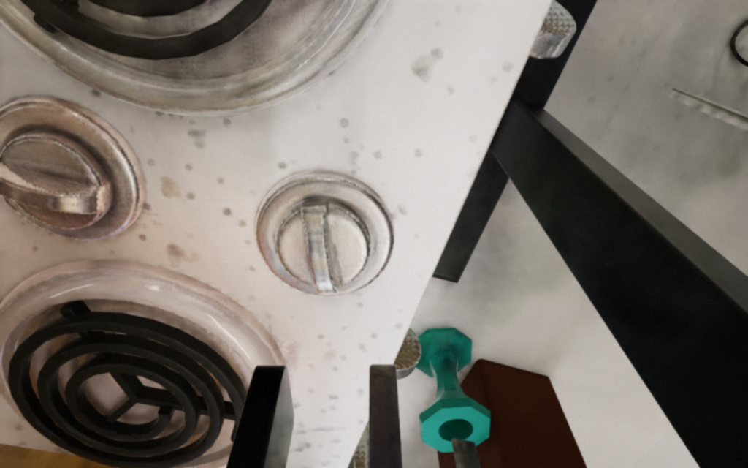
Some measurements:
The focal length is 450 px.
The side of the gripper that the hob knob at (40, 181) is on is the left.
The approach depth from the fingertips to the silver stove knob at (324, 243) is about 6 centimeters.
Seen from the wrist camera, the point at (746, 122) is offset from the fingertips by 14 centimeters right.
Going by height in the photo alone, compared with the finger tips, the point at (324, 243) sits higher.
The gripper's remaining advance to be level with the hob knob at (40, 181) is 6 centimeters.
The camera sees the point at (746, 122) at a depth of 16 centimeters.
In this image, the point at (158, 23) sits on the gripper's left.
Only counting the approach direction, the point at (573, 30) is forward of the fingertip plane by 12 centimeters.
